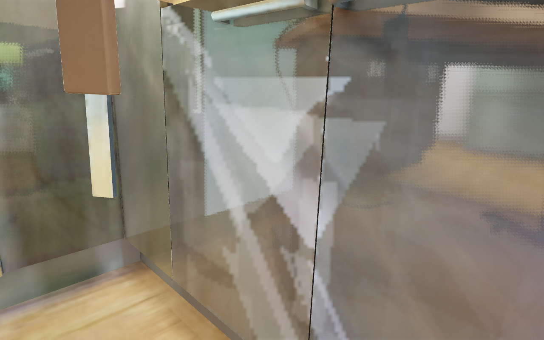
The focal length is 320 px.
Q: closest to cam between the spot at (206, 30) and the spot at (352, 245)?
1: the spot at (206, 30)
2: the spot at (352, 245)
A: 2
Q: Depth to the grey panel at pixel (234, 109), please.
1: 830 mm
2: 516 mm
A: 2
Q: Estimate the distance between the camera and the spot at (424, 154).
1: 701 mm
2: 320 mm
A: 2
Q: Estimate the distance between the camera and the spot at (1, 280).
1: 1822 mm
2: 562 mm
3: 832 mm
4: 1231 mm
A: 3
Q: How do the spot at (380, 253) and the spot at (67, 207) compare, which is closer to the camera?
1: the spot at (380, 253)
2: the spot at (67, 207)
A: 1
